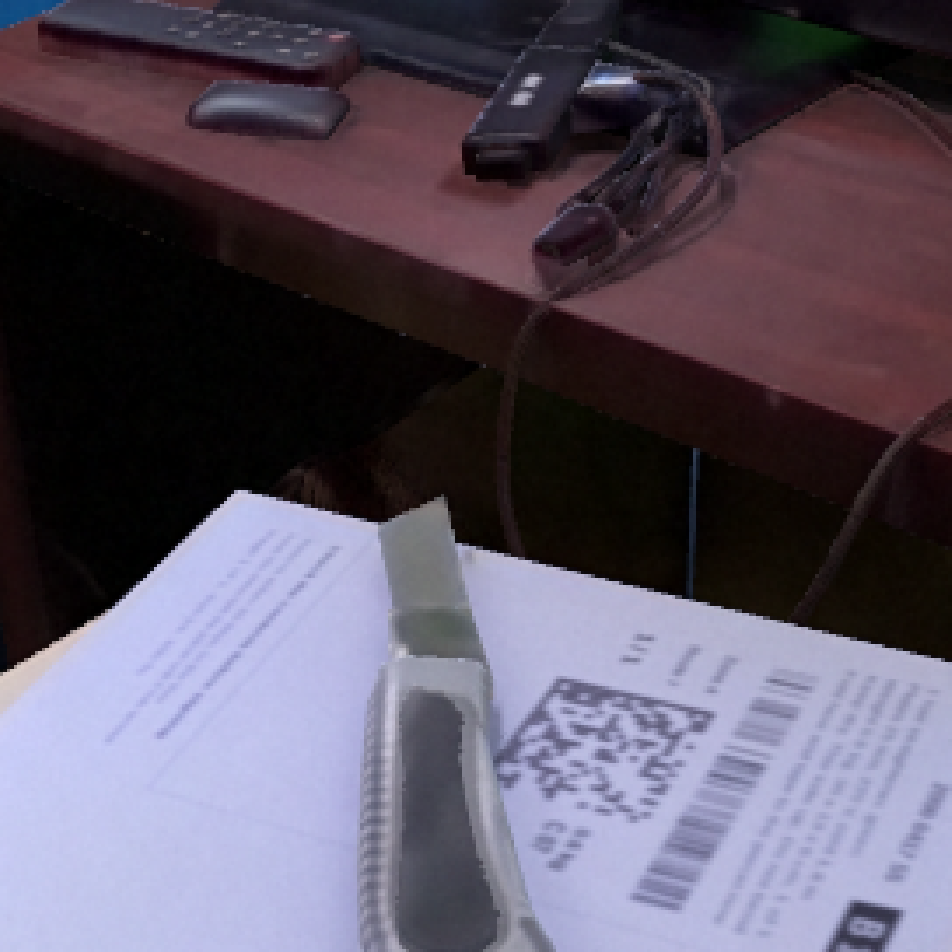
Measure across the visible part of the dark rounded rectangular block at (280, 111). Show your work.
Actual size ≈ 5.7 cm
Opposite edges: (192, 103), (346, 117)
Size in pixels = sqrt((346 - 192)^2 + (117 - 103)^2) = 155 px
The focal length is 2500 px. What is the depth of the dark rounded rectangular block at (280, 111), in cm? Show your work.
Depth = focal length * actual size / size in pixels = 2500 * 5.7 / 155 = 91.9 cm
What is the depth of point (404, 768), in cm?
50.3
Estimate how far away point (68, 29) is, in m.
0.99
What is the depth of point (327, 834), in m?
0.51
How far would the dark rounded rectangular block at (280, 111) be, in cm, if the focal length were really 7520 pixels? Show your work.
Depth = focal length * actual size / size in pixels = 7520 * 5.7 / 155 = 276.5 cm
